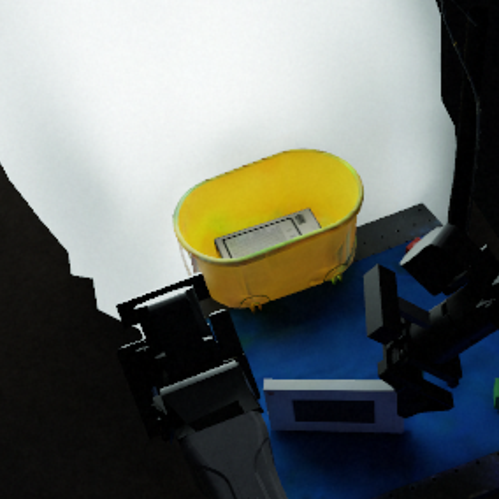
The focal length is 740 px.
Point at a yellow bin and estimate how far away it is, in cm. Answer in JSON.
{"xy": [299, 257], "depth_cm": 112.8}
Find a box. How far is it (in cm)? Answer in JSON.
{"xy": [297, 406], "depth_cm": 99.1}
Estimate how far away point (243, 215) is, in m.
1.305
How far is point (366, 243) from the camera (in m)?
1.249
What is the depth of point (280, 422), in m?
1.027
